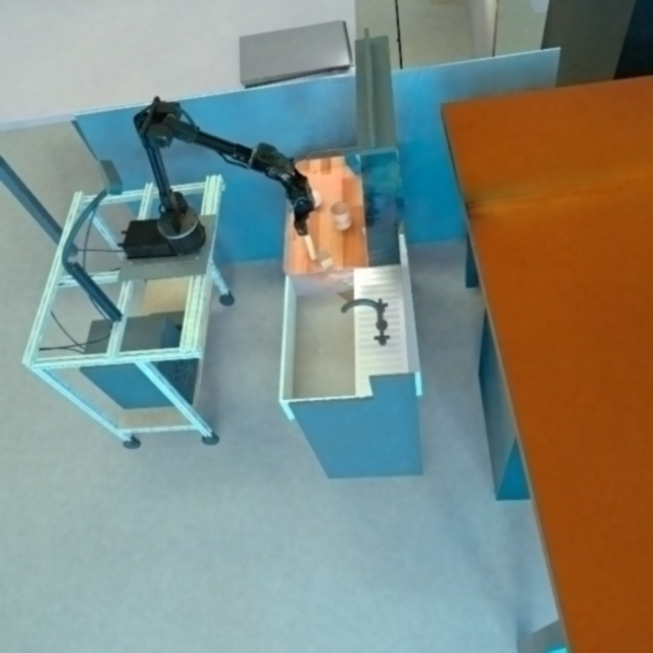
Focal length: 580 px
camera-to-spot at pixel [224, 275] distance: 7 feet
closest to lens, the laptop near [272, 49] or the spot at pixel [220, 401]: The laptop near [272, 49]
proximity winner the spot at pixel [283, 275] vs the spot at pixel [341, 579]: The spot at pixel [341, 579]
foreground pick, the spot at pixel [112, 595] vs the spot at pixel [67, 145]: The spot at pixel [112, 595]
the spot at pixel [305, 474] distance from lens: 6 feet
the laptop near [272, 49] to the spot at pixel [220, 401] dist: 4 feet
